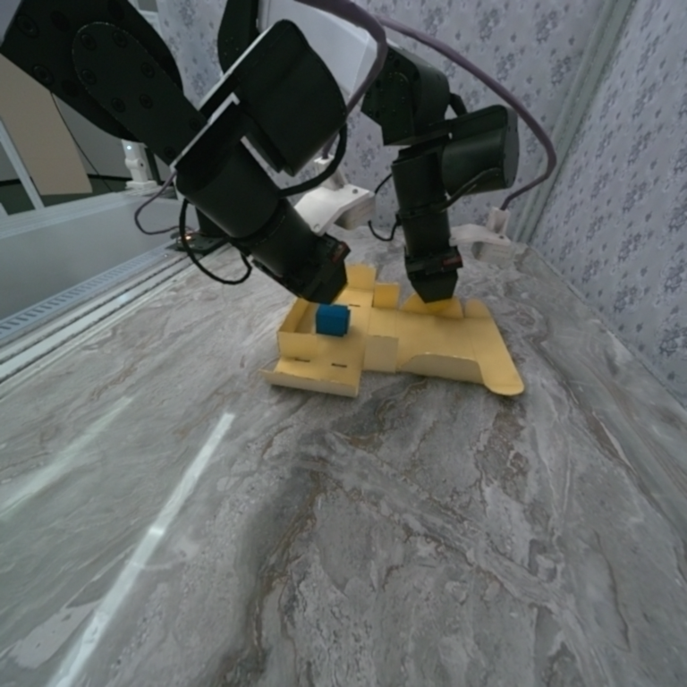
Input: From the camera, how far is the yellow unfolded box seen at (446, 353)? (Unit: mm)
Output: 380 mm
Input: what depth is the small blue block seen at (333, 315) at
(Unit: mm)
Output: 382 mm
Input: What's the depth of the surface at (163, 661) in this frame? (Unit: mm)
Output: 158 mm
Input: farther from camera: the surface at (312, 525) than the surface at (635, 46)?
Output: No
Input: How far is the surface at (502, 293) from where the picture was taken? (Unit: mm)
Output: 543 mm
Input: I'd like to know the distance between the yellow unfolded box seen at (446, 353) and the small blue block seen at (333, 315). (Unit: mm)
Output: 154 mm
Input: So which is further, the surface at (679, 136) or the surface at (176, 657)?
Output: The surface at (679, 136)
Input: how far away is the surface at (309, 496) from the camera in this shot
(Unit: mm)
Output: 232 mm
